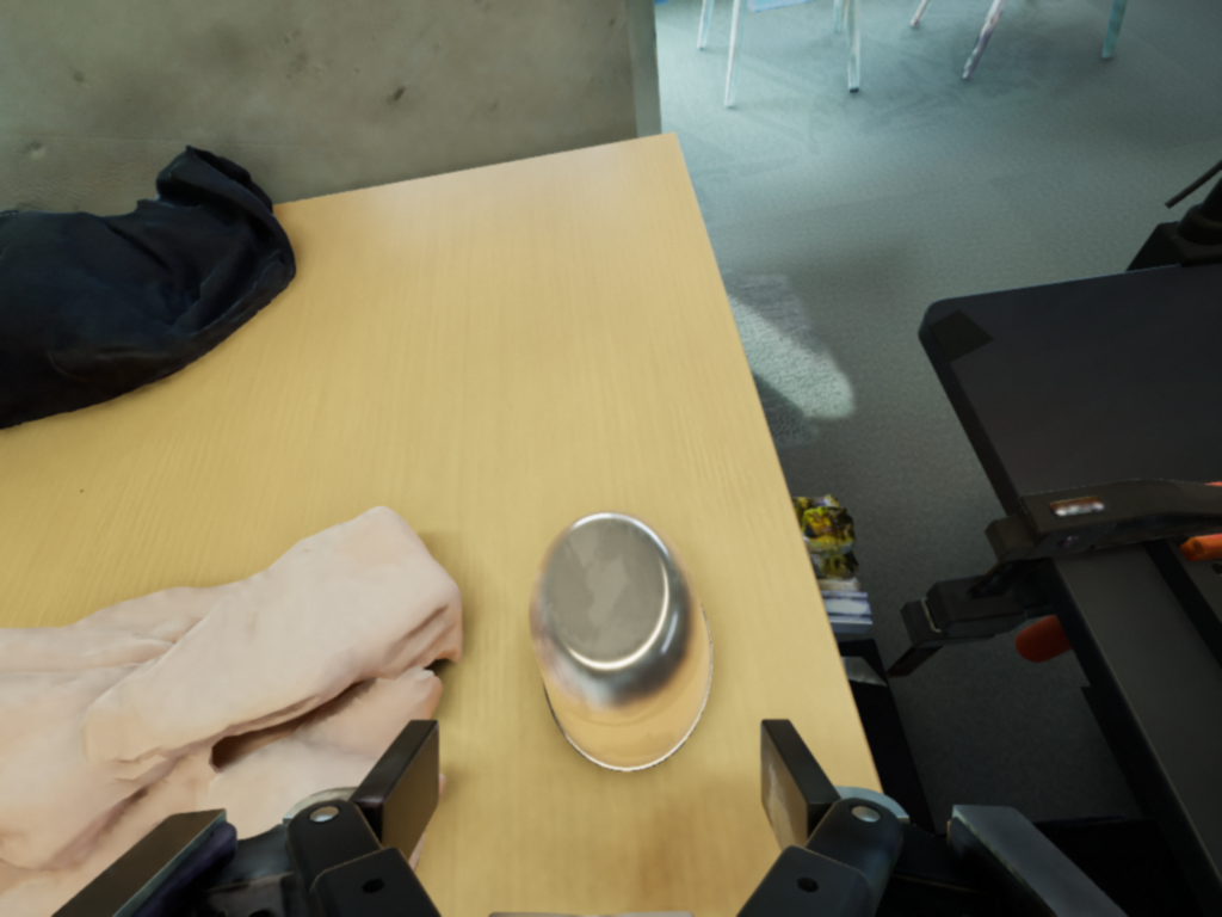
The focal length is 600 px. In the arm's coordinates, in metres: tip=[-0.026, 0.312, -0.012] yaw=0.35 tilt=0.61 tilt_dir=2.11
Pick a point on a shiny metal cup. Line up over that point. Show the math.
Shiny metal cup: at (612, 615)
Spot straight below the gripper: (631, 777)
Gap right in the picture ≈ 0.001 m
Gap up in the picture ≈ 0.042 m
Picture right, in the arm's axes = (cos(yaw), sin(yaw)) = (cos(0.35), sin(0.35)) = (0.939, 0.343)
Picture up, in the arm's axes = (-sin(yaw), cos(yaw)) = (-0.343, 0.939)
Move = gap right × picture right + gap up × picture up = 0.001 × (0.939, 0.343) + 0.042 × (-0.343, 0.939) = (-0.013, 0.040) m
New position = tip + move = (-0.026, 0.312) + (-0.013, 0.040) = (-0.039, 0.352) m
Length of the move = √((-0.013)² + 0.040²) = 0.042 m
Already lined up (within 0.02 m)? 0.042 ≥ 0.02, so no
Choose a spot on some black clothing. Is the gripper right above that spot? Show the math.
Black clothing: at (61, 291)
Spot straight below the gripper: (631, 777)
Gap right in the picture ≈ -0.336 m
Gap up in the picture ≈ 0.260 m
Picture right, in the arm's axes = (cos(yaw), sin(yaw)) = (cos(0.35), sin(0.35)) = (0.939, 0.343)
Picture up, in the arm's axes = (-sin(yaw), cos(yaw)) = (-0.343, 0.939)
Move = gap right × picture right + gap up × picture up = -0.336 × (0.939, 0.343) + 0.260 × (-0.343, 0.939) = (-0.405, 0.129) m
New position = tip + move = (-0.026, 0.312) + (-0.405, 0.129) = (-0.431, 0.441) m
Length of the move = √((-0.405)² + 0.129²) = 0.425 m
Lined up (within 0.02 m)? 0.425 ≥ 0.02, so no
